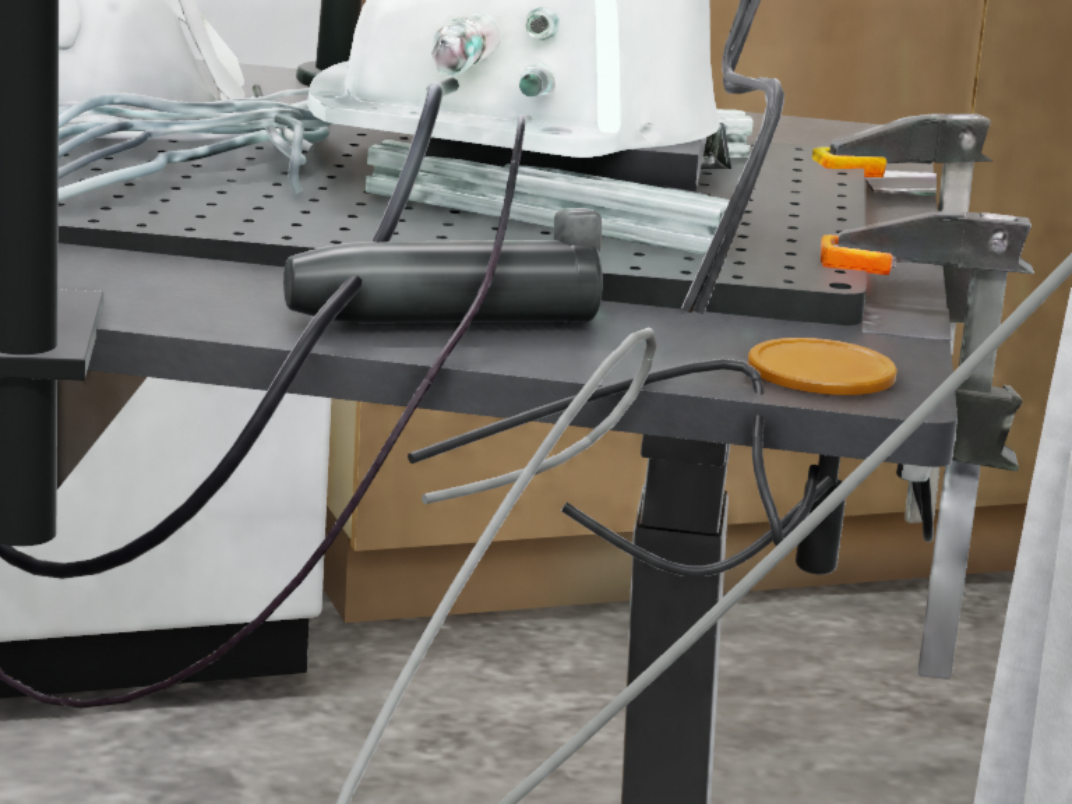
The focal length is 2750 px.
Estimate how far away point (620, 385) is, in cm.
123.9
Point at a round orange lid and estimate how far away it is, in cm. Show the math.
Location: (783, 362)
Endpoints: (748, 358), (895, 373)
Span in pixels = √((895 - 748)² + (373 - 358)²) = 148 px
Actual span ≈ 6.8 cm
Distance = focal length × actual span / span in pixels = 2750 × 6.8 / 148 = 126.4 cm
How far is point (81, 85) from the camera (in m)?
1.572
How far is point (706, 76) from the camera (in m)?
1.479
